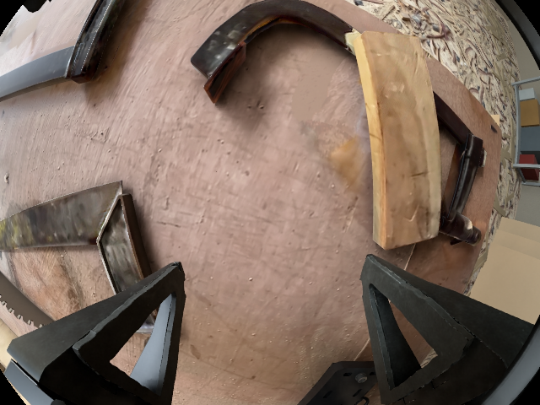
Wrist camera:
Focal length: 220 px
Which of these two is further from the camera: point (163, 396), the dark metal try square at pixel (104, 225)?
the dark metal try square at pixel (104, 225)
How far is it from the dark metal try square at pixel (104, 225) over to point (111, 251)?
0.022m
For this image, determine the depth of the wooden block at pixel (415, 203).
0.143m
For this image, determine the depth of point (401, 168).
0.137m
Along the viewing direction, how far away is point (132, 253)?
0.142m
i need the depth for point (459, 120)
0.154m
How far away does point (111, 251) sit from the point where this was shot?
0.140m
